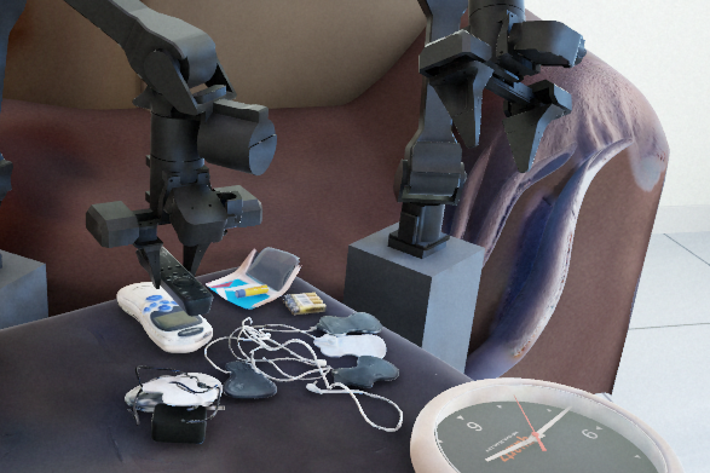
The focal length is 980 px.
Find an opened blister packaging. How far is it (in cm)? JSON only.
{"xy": [282, 265], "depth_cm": 124.6}
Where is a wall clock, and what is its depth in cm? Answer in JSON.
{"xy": [556, 454], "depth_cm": 89.3}
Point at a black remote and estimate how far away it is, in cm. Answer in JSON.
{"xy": [174, 270], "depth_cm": 109.6}
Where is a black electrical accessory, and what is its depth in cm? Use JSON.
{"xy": [173, 424], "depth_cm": 94.0}
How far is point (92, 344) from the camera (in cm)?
111.2
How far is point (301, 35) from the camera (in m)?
1.898
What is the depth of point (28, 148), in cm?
169.0
